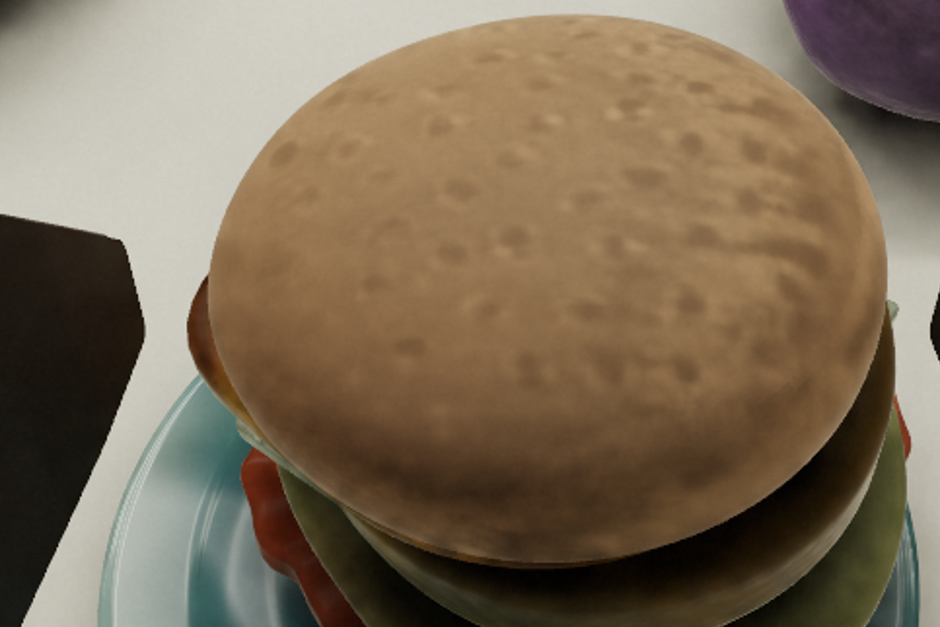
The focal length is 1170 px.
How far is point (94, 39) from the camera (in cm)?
23.2
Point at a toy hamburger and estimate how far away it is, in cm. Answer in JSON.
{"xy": [563, 439], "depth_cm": 9.8}
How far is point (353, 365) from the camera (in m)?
0.102
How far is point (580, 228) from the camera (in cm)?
10.5
